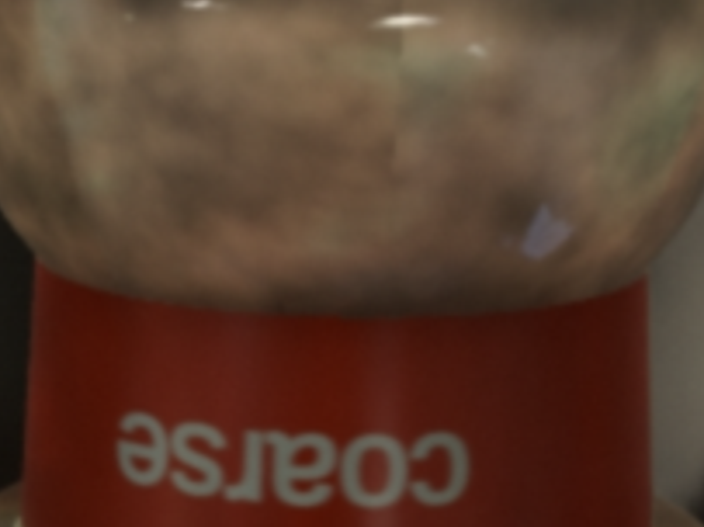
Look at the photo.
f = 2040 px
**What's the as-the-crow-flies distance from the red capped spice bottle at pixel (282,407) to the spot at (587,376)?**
Approx. 16 mm

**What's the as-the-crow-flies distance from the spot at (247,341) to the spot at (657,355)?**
Approx. 47 mm

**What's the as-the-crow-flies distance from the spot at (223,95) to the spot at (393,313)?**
Approx. 14 mm

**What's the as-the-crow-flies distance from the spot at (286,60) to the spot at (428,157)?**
Approx. 8 mm

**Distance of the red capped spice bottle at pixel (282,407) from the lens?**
Approx. 97 mm

